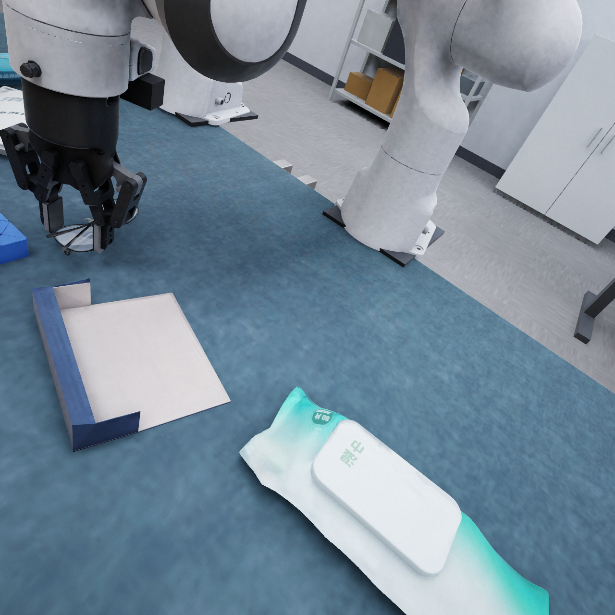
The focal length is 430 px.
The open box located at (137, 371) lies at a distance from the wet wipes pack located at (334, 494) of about twenty-one centimetres.
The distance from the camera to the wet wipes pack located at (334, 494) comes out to thirty-four centimetres.
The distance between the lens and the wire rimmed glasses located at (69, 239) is forty-seven centimetres.
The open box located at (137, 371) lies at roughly forty centimetres from the camera.
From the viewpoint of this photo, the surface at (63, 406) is thirty-four centimetres away.
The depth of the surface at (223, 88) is eighty-eight centimetres.
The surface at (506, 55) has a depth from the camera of fifty-one centimetres.
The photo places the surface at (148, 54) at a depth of forty-one centimetres.
